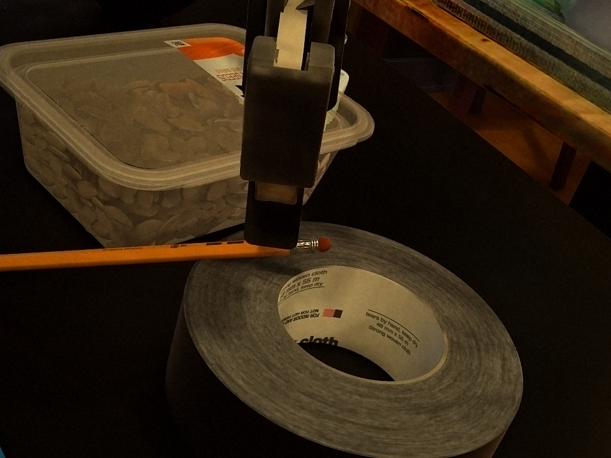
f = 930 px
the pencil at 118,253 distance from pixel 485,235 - 26.7cm.
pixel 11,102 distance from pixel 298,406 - 32.0cm.
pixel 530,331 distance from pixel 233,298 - 20.3cm.
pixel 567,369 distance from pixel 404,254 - 11.9cm.
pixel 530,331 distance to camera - 52.8cm.
